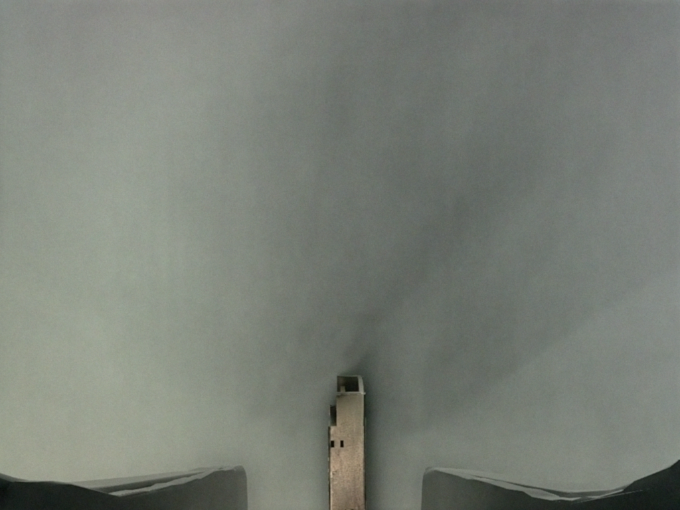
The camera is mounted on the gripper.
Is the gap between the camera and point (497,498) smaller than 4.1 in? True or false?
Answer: True
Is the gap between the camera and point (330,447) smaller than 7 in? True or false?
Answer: True
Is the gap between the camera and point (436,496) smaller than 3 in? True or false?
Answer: False
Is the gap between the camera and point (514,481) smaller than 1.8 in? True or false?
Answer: False
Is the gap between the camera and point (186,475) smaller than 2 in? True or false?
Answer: False
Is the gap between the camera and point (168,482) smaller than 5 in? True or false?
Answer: True
